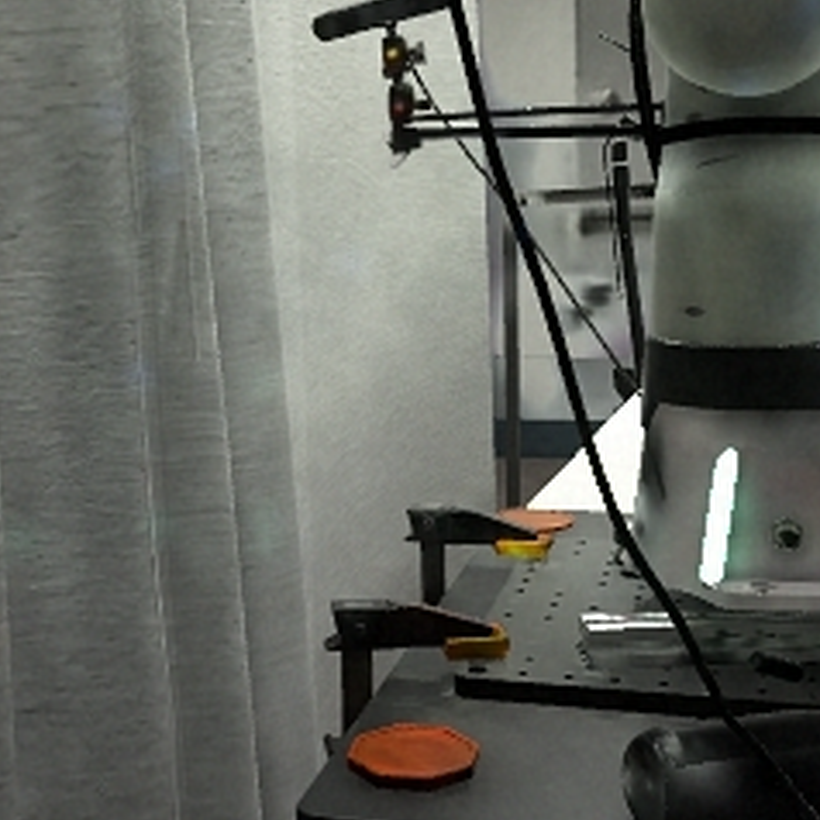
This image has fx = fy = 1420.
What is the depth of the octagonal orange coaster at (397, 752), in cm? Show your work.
Real size ≈ 6.4 cm
Edges: (348, 751), (474, 764)
Size in the image = sqrt((474 - 348)^2 + (764 - 751)^2) = 127 px
Depth = focal length * real size / size in the image = 1420 * 6.4 / 127 = 71.6 cm
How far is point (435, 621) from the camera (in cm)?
82.0
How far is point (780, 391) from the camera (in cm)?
78.7
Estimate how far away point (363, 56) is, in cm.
217.8
